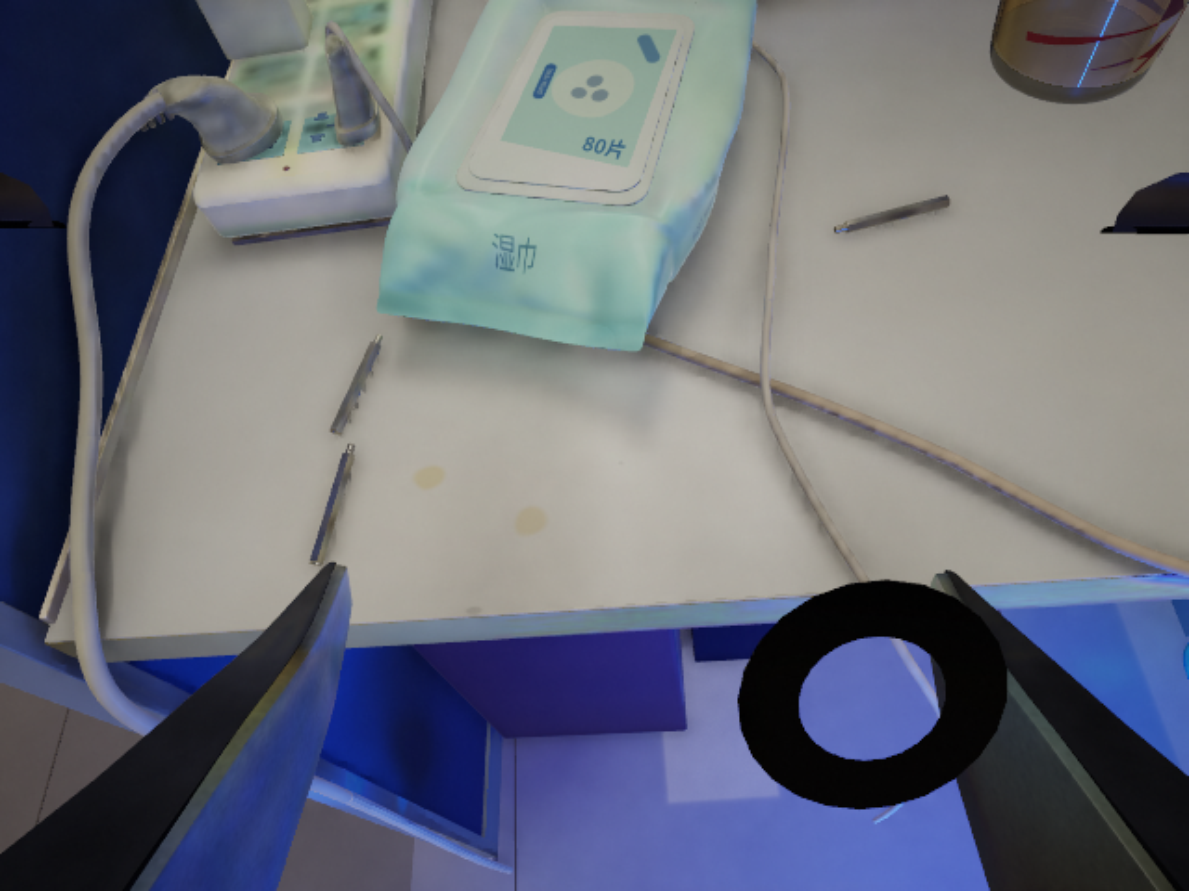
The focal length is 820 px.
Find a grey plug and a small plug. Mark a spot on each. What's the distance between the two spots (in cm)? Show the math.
Grey plug: at (194, 99), depth ≈ 35.4 cm
Small plug: at (359, 123), depth ≈ 36.6 cm
Offset in the image plane ≈ 6.8 cm
Depth offset = 36.6 − 35.4 = 1.2 cm
Straight-line distance = √(offset in the image plane² + depth offset²) = √(6.8² + 1.2²) = 6.9 cm
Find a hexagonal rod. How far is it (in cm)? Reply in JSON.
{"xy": [365, 370], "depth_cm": 34.2}
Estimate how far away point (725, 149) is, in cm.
34.2
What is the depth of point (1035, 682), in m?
0.100
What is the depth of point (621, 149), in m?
0.331
